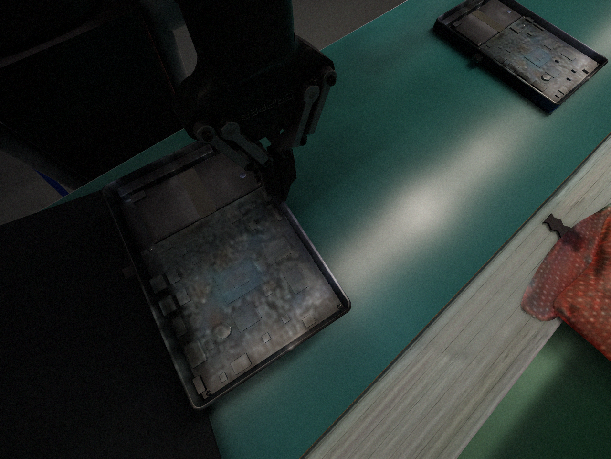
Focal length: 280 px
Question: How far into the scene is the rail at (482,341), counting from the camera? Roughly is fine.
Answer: The rail at (482,341) is at a depth of 0.27 m.

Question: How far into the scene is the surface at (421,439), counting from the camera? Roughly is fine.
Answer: The surface at (421,439) is at a depth of 0.24 m.

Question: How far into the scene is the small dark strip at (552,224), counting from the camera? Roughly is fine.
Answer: The small dark strip at (552,224) is at a depth of 0.31 m.

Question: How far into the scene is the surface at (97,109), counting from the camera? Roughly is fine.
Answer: The surface at (97,109) is at a depth of 0.29 m.

